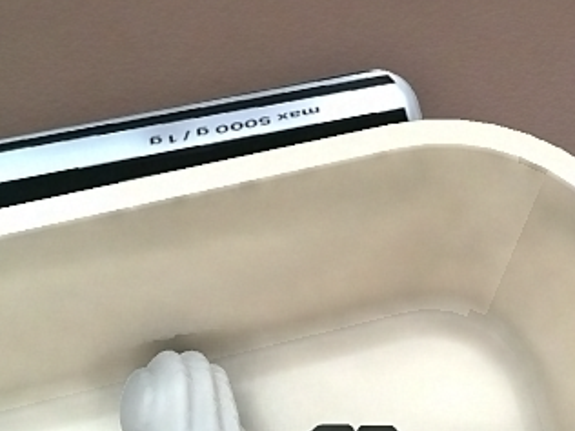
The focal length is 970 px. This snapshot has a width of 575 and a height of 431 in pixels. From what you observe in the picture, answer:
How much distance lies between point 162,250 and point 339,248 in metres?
0.030

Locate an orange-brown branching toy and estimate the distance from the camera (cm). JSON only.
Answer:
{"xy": [195, 408], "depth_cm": 17.4}

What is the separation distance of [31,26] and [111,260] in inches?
5.26

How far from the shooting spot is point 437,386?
0.189 meters

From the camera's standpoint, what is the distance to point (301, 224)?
0.159 m

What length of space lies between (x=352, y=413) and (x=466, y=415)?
0.022 meters

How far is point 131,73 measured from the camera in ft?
0.861

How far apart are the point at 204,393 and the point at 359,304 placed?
0.111ft

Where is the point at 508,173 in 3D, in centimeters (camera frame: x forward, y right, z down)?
(14.7, 3.4, -0.6)

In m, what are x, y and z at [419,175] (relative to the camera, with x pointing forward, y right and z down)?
(0.152, 0.021, -0.006)

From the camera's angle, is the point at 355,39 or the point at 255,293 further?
the point at 355,39

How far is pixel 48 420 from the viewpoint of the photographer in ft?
0.637

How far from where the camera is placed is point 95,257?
15.5 cm

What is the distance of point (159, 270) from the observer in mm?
162

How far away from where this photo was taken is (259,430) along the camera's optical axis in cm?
19.0

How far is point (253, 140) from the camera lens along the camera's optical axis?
0.231m
